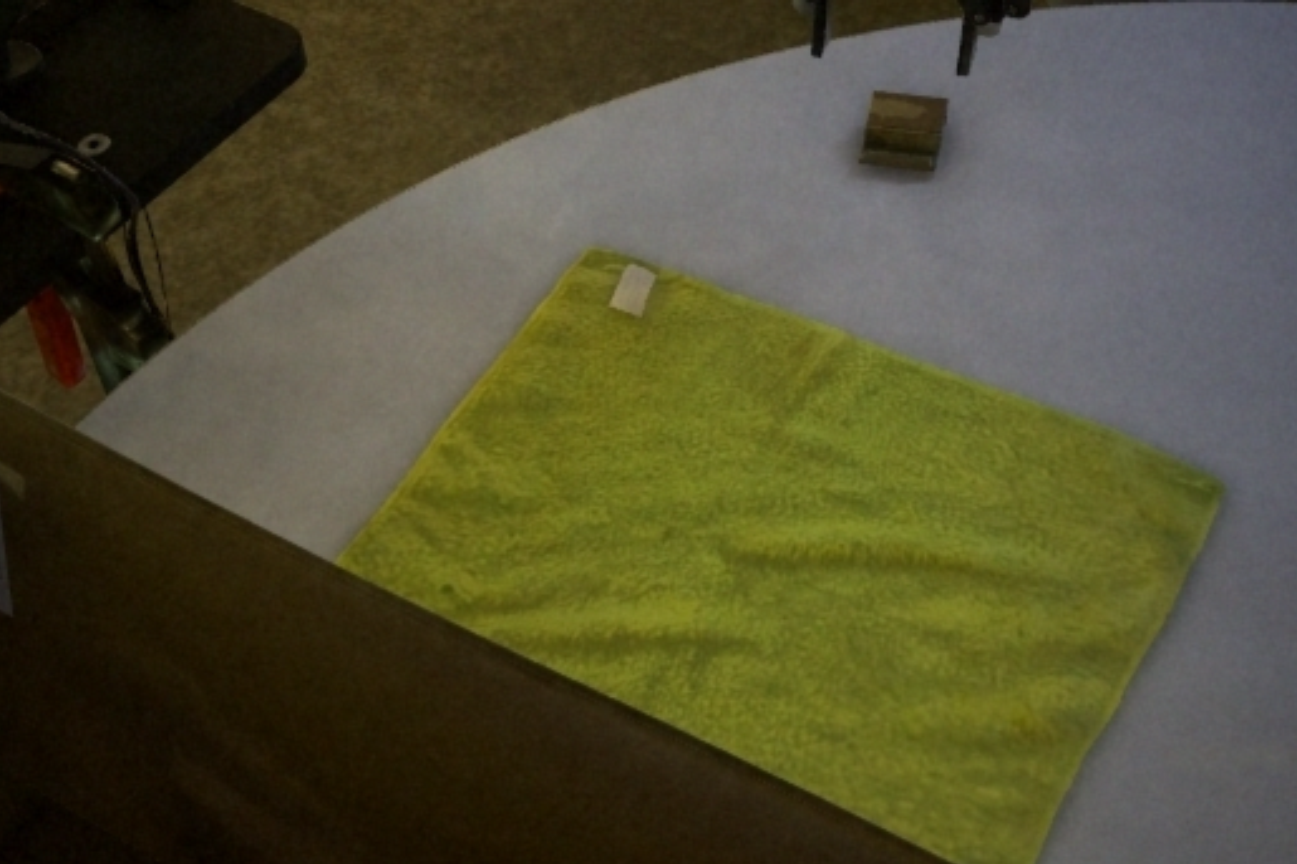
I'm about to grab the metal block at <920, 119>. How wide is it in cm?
4.3
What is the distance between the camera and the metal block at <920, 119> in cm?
99.1
